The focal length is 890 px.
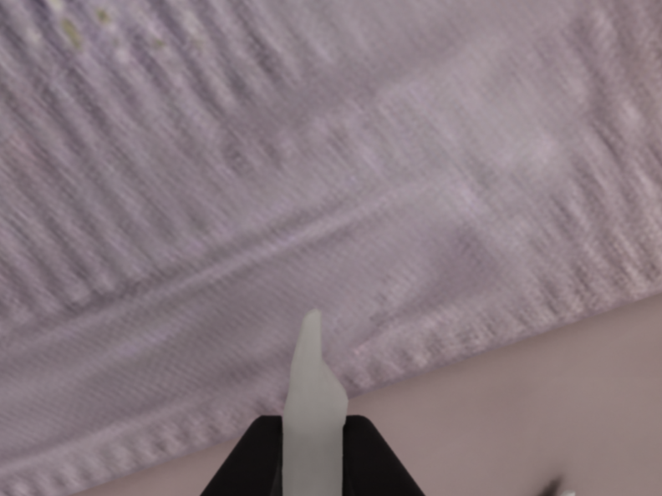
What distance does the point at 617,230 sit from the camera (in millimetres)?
125

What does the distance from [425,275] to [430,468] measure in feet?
0.16

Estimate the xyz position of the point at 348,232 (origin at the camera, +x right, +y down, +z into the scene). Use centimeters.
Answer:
(0.2, -0.2, 12.5)

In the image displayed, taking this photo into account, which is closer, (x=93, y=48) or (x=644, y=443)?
(x=93, y=48)

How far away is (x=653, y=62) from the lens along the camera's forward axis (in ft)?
0.38

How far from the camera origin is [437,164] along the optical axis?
0.12 meters

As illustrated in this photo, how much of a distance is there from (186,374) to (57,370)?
0.02 metres

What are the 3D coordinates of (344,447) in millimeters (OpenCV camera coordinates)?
(1, 22, 96)

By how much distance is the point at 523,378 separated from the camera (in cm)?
15.1

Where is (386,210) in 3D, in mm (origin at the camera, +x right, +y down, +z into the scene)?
(8, -5, 123)

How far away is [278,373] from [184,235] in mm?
27

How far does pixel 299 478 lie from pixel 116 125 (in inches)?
2.01

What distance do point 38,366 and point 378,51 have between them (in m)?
0.07

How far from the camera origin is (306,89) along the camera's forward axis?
0.12 metres

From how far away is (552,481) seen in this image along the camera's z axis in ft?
0.55

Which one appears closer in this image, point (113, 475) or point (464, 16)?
point (464, 16)

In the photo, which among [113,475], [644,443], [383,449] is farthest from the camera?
[644,443]

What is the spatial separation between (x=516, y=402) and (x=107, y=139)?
0.271 ft

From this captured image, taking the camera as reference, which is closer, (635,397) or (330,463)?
(330,463)

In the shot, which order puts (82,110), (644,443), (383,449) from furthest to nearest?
(644,443) → (82,110) → (383,449)

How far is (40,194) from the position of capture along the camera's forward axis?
0.12m

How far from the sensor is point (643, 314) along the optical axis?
0.482ft

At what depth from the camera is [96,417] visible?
138 millimetres
